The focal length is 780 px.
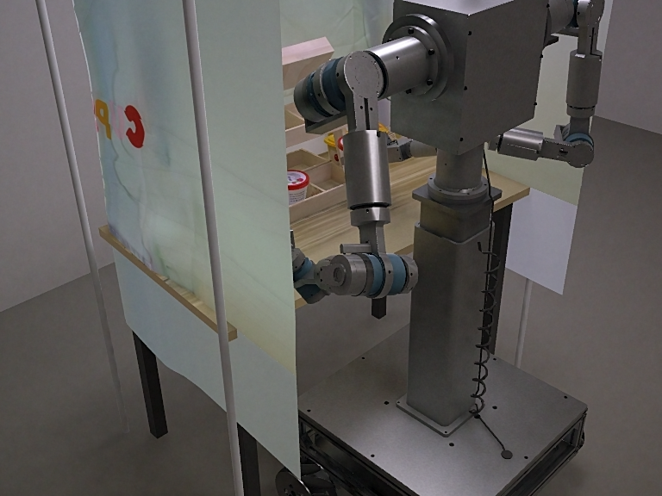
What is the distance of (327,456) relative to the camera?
212.9 cm

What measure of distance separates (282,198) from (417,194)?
477 mm

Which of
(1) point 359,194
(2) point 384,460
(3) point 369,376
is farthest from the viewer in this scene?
(3) point 369,376

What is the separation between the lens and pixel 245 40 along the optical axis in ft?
4.225

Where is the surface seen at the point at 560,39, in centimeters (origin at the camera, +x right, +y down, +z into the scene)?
(59.0, -53.7, 201.4)

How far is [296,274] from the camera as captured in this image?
5.020 ft

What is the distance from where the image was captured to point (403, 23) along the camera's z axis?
4.815 feet

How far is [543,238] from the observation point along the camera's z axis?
2291 mm

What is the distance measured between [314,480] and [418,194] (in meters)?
0.828

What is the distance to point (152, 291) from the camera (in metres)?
1.948

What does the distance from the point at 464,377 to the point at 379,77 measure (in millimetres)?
933

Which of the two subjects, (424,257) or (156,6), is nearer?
(156,6)

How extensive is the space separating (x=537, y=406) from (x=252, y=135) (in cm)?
117.4

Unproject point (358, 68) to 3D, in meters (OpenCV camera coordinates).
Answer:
(0.045, -0.299, 1.302)

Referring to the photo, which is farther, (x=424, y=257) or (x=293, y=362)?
(x=424, y=257)

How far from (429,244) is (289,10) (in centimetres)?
84.2

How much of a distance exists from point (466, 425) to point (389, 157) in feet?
2.382

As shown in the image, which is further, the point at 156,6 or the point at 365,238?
the point at 156,6

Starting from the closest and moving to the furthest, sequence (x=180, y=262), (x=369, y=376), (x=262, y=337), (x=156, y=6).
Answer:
(x=156, y=6) → (x=262, y=337) → (x=180, y=262) → (x=369, y=376)

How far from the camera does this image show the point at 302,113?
4.589ft

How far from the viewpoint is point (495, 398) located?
2122 mm

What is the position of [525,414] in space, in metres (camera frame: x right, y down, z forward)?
(0.513, 0.440, 2.067)

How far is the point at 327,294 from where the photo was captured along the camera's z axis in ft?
5.075
